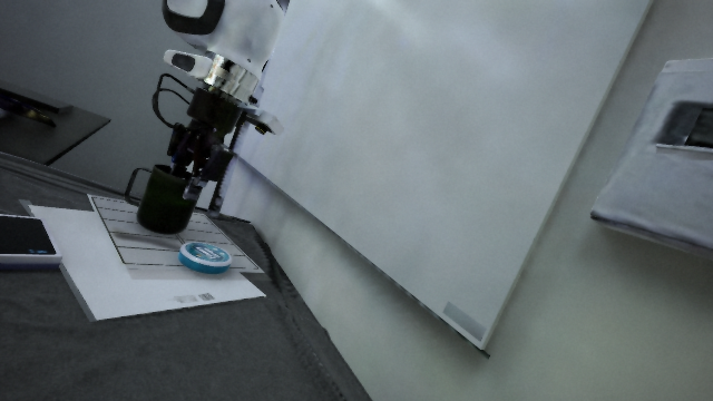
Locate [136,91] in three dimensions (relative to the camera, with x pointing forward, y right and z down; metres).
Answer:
(2.039, -1.414, -0.698)

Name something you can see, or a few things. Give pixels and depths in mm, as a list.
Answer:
- dark mug (159,198): 514 mm

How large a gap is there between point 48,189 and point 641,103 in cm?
80.3

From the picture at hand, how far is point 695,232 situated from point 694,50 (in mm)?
143

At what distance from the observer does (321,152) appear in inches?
23.71

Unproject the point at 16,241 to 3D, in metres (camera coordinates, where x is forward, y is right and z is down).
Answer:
(0.345, -0.370, 0.044)

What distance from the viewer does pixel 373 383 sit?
368mm

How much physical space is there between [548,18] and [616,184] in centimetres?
18.6

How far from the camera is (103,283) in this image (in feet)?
1.180

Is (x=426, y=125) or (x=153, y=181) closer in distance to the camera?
(x=426, y=125)

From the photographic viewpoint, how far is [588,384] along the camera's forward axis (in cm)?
22.1

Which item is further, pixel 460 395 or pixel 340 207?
pixel 340 207

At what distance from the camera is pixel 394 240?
382 mm

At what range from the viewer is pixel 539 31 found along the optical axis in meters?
0.311

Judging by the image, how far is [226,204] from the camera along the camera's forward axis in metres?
1.084

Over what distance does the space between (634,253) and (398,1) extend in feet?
1.678

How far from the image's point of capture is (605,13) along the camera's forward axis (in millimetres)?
267

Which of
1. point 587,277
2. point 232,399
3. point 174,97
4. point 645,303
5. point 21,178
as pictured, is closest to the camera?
point 645,303
